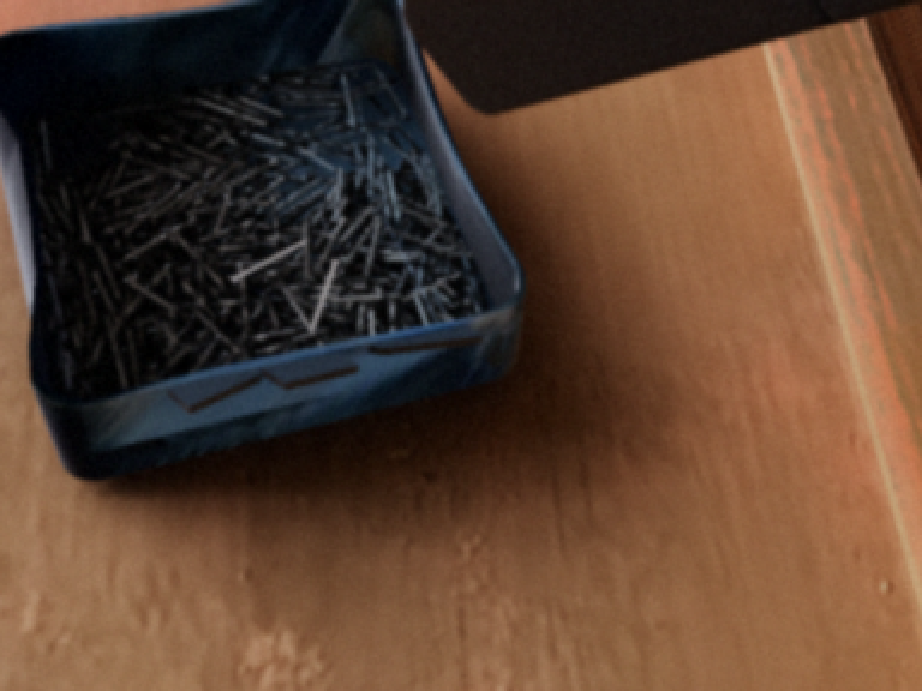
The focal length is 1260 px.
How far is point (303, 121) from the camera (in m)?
0.331
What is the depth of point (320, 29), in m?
0.331
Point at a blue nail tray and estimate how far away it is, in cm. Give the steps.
Location: (18, 97)
Opposite edges: (19, 264), (458, 155)
Span in pixels = √((458 − 19)² + (264 − 155)²) = 452 px
Physical span ≈ 10.6 cm
Distance = focal length × physical span / span in pixels = 1260 × 10.6 / 452 = 29.5 cm
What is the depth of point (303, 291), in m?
0.304
